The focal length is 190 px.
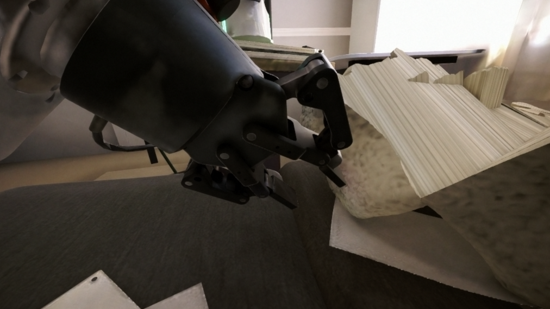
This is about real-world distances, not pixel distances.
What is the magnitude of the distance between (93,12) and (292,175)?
37.6cm

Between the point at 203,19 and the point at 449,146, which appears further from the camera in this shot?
the point at 449,146

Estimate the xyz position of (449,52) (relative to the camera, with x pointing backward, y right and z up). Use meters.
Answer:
(-0.871, 0.816, 0.476)

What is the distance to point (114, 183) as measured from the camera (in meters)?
0.39

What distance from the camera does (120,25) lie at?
0.06m

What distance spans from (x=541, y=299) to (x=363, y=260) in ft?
0.44

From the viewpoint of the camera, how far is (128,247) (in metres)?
0.24

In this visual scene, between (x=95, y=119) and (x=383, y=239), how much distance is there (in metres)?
0.30

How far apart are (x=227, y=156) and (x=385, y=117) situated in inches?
8.17

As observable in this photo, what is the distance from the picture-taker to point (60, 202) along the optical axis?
1.037 ft

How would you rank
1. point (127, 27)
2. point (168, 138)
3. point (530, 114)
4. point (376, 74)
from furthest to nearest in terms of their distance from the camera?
point (530, 114), point (376, 74), point (168, 138), point (127, 27)

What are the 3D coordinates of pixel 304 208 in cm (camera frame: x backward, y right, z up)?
(-32.2, 5.1, -9.4)

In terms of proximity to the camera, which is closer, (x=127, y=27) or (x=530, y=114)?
(x=127, y=27)

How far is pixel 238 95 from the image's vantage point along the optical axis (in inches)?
3.95

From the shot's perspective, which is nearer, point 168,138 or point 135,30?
point 135,30

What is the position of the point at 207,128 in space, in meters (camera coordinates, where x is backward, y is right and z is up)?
(-0.115, -0.041, 0.016)

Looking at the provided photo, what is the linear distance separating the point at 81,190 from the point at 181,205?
0.715ft

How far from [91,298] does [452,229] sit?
17.11 inches

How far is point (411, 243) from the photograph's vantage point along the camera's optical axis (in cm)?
23.1

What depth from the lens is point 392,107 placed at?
247 millimetres

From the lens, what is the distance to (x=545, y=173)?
0.12m

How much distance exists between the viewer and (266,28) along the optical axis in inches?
21.40

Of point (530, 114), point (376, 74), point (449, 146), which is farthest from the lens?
point (530, 114)
